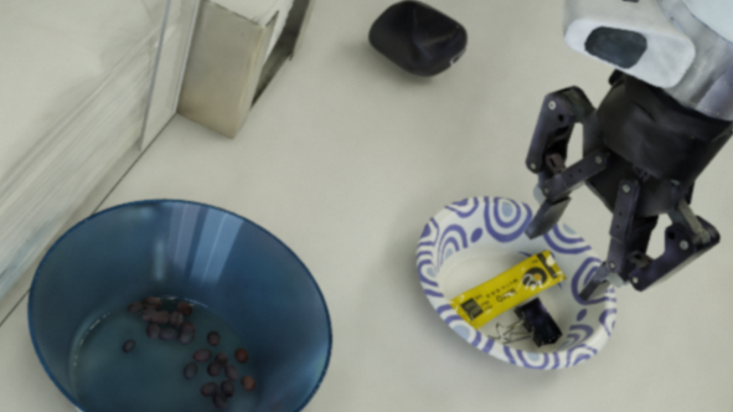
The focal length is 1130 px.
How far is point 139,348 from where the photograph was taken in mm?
703

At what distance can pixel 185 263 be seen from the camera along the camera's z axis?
0.727 metres

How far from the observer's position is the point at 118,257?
70.5cm

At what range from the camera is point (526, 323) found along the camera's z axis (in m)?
0.800

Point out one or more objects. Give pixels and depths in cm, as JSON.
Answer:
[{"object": "metal napkin holder", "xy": [217, 101], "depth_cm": 83.4}, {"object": "blue bowl", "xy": [93, 325], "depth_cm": 70.5}, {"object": "binder clip", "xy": [551, 334], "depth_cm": 79.8}, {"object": "yellow condiment packet", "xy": [547, 274], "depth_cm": 83.1}]

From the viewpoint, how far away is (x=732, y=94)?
0.602m

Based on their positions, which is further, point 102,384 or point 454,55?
point 454,55

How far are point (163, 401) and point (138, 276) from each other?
0.085m

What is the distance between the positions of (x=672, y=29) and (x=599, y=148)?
12.3 cm

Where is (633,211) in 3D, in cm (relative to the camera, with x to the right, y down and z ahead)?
(16.3, 0.3, 69.1)

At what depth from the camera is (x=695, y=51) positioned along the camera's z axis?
1.940 feet

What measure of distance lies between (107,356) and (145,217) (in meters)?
0.088

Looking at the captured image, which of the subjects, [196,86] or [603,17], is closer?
[603,17]

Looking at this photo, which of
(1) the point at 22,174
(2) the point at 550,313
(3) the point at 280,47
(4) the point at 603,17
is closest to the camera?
(4) the point at 603,17

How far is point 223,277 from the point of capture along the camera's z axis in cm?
72.9

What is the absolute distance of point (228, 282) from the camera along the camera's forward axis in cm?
72.9

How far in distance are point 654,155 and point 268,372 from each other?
270 mm

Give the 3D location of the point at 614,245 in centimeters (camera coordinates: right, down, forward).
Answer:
(15.6, 2.5, 71.0)
